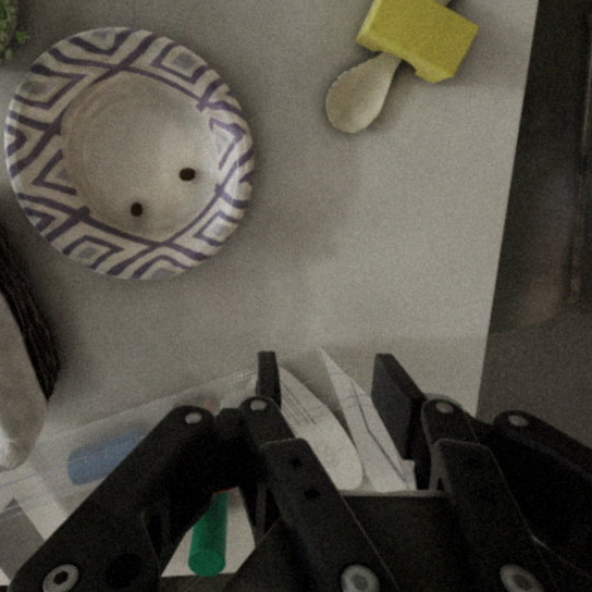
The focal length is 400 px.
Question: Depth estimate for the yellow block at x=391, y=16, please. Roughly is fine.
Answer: About 9 inches.

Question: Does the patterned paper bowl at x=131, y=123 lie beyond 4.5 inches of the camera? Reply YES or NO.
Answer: YES.

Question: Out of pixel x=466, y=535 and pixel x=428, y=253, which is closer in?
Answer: Pixel x=466, y=535.

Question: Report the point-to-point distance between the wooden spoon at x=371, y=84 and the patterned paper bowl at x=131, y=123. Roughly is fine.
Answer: About 6 inches.

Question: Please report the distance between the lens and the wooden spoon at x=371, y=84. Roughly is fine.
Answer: About 10 inches.

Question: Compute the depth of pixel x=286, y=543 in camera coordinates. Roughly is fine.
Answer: About 3 inches.

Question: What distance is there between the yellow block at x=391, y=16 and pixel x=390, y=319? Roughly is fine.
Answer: About 8 inches.

